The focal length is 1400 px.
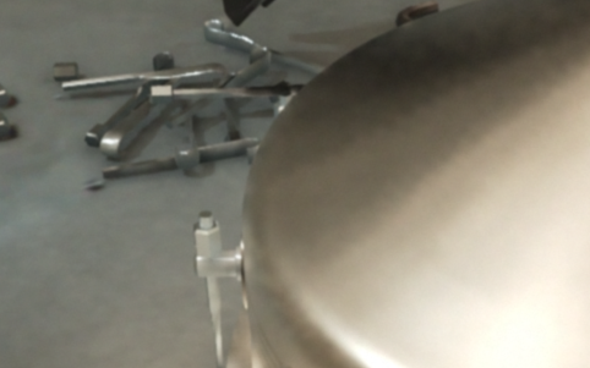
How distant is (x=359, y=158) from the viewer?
50.8 centimetres

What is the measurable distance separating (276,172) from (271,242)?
0.141 ft

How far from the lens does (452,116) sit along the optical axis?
498 mm

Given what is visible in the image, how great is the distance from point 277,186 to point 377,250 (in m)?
0.068

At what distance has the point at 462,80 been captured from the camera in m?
0.516

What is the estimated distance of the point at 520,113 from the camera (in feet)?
1.577

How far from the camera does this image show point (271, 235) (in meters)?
0.498

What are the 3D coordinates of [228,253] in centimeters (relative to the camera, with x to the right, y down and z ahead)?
(-2.6, 2.8, 55.4)

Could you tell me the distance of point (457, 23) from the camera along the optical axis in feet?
1.916

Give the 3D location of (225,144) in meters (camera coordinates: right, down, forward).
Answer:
(-0.037, -0.021, 0.762)

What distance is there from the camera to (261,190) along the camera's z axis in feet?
1.721

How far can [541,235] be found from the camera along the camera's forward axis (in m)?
0.441
